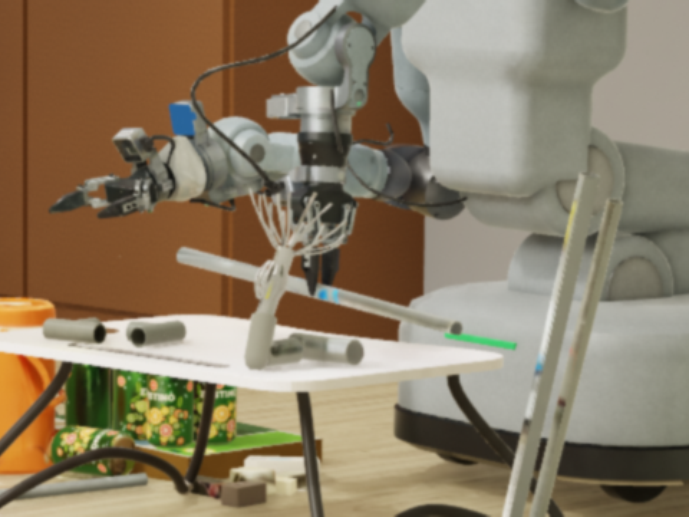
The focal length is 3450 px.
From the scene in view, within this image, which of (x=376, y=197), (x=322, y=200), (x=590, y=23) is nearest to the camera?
(x=322, y=200)

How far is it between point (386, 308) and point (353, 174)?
0.624 metres

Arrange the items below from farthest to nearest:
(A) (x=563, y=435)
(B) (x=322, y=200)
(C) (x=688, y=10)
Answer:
(C) (x=688, y=10) → (B) (x=322, y=200) → (A) (x=563, y=435)

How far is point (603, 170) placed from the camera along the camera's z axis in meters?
4.657

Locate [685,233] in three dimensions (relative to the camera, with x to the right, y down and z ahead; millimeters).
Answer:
(472, -35, 4777)

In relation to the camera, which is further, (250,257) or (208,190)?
(250,257)

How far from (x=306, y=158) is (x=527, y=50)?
43.8 cm

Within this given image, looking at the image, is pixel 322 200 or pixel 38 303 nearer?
pixel 322 200

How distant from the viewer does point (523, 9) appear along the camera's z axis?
14.806 feet

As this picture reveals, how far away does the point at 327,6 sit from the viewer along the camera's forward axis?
13.798 ft

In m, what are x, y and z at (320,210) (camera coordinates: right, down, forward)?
(-0.029, -0.059, 4.220)

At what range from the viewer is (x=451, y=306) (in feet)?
15.664

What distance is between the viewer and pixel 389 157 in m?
4.889

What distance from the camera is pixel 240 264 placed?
170.61 inches

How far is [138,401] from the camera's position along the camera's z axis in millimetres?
4902

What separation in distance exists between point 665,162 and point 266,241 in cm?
157.3

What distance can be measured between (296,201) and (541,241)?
2.226ft

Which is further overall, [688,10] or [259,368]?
[688,10]

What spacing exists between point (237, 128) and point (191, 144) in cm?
7.2

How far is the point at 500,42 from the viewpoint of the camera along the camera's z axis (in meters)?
4.538

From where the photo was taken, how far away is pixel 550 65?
4538 millimetres

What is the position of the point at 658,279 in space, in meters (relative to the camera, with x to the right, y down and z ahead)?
(0.430, 0.029, 4.728)

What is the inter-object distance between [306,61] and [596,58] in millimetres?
528
